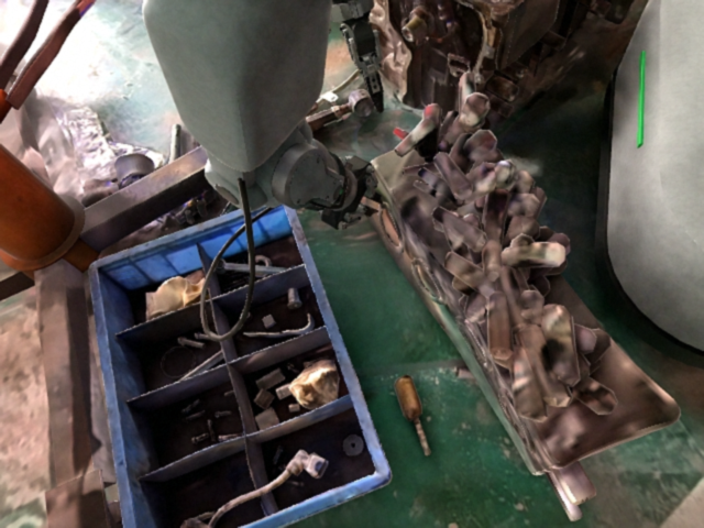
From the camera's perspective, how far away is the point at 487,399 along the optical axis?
2.411ft

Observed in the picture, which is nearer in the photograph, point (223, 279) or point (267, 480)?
point (267, 480)

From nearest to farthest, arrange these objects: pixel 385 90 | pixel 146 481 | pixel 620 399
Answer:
pixel 620 399, pixel 146 481, pixel 385 90

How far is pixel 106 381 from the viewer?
702 mm

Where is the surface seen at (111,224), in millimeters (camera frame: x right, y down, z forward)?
(-386, -63, 839)

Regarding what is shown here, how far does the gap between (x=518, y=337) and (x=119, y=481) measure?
0.51m

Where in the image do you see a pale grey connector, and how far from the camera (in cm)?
[315, 465], 62.2 cm

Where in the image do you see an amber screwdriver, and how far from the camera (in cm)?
(411,405), 71.5 cm

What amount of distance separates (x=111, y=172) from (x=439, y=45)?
0.64 m

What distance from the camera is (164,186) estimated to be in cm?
84.6

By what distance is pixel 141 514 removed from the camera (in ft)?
2.11

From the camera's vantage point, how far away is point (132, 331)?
765 mm

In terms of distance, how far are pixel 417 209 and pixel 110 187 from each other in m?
0.57

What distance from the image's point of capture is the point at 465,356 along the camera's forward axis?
2.487 ft

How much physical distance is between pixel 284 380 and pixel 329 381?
93 mm

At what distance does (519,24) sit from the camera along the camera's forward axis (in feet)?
2.36

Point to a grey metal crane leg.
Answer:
(138,212)

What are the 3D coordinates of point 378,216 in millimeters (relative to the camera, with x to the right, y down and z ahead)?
(42, -75, 817)

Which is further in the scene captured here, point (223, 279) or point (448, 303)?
point (223, 279)

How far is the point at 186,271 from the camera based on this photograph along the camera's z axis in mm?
866

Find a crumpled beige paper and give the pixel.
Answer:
(318,386)
